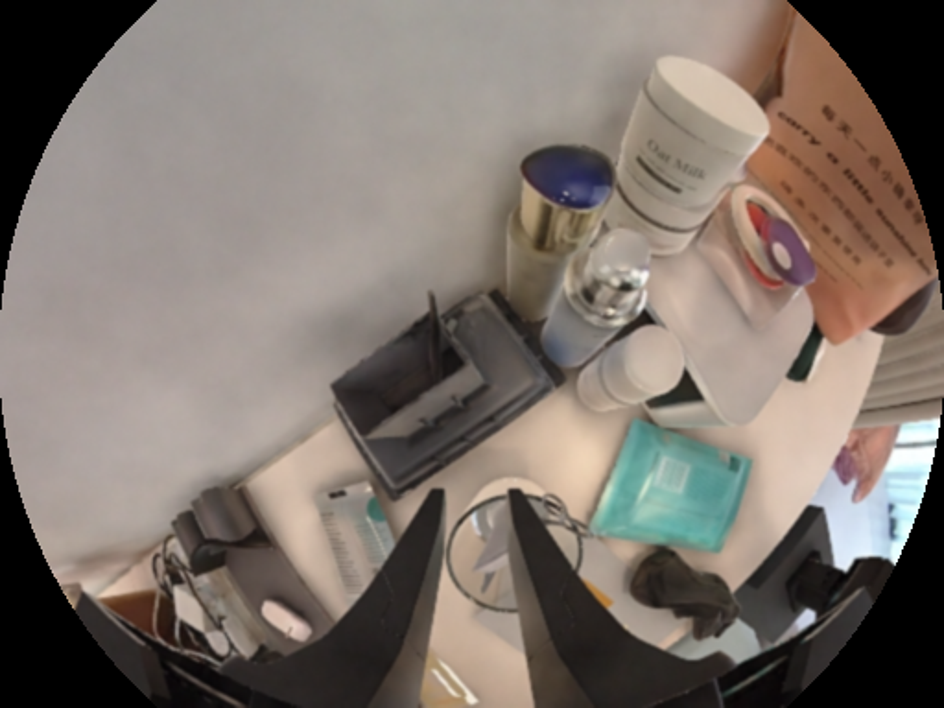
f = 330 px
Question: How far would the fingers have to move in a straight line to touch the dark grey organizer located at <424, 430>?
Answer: Estimated at 12 cm.

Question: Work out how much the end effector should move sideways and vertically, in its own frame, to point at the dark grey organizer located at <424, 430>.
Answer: It's 3 cm left and 6 cm down in the gripper's frame.

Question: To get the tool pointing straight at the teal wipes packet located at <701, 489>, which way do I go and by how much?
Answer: I'd say 20 cm right and 12 cm down.

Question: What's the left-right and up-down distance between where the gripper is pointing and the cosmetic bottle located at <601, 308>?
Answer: Roughly 6 cm right and 4 cm up.

